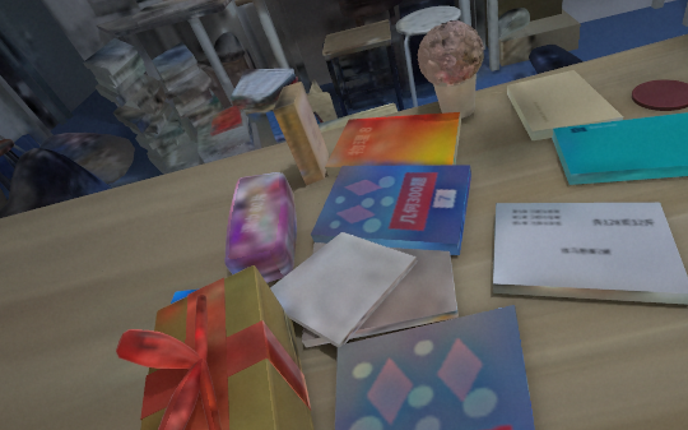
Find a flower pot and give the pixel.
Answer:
(447,49)

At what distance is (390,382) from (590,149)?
1.467ft

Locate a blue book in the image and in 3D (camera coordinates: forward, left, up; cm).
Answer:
(431,192), at (60.8, -13.4, 3.5)

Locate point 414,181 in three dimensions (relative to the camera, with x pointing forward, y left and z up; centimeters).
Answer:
(63.6, -11.4, 5.3)

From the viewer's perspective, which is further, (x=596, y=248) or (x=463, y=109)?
(x=463, y=109)

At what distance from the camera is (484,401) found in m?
0.384

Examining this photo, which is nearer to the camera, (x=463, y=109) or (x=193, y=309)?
(x=193, y=309)

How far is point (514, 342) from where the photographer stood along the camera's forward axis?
1.362 ft

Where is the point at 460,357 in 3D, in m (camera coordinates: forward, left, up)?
(0.421, -0.122, -0.149)

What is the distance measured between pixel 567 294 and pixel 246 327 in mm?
351

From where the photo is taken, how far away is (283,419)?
34.9 cm

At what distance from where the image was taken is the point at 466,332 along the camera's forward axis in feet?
1.437

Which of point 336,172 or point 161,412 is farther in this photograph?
point 336,172

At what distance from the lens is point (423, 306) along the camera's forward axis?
1.577ft

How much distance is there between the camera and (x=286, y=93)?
68.0cm

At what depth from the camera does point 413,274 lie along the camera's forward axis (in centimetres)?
51.8

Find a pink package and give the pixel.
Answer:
(254, 243)

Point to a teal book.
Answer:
(595, 155)

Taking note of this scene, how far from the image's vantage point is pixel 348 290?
1.693 feet

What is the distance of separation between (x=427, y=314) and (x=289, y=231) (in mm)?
252

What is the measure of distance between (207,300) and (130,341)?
0.091 metres
